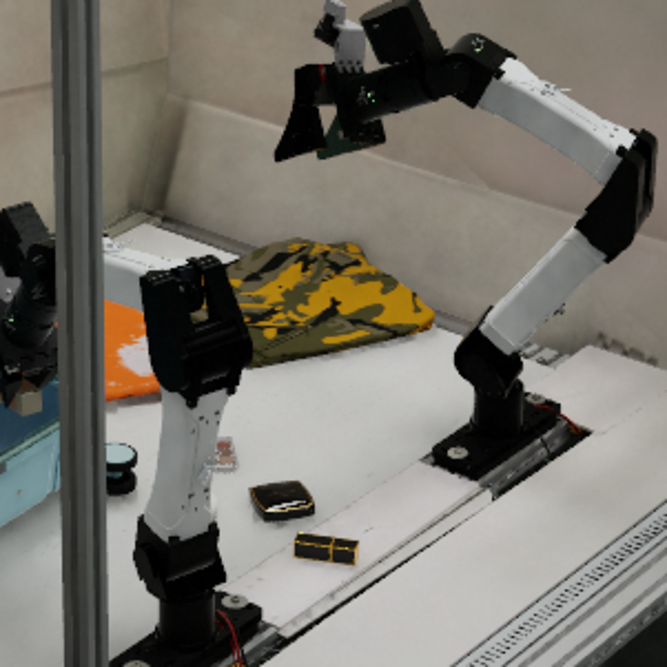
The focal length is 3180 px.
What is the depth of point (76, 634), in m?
2.87
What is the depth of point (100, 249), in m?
2.71
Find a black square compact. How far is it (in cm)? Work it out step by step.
Location: (289, 495)
Edge pixels: (251, 505), (312, 497)
Size in pixels = √((312 − 251)² + (505 − 497)²) = 62 px
Actual size ≈ 7.4 cm
Depth = focal length × actual size / size in pixels = 3180 × 7.4 / 62 = 379.5 cm
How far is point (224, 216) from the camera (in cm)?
455.3
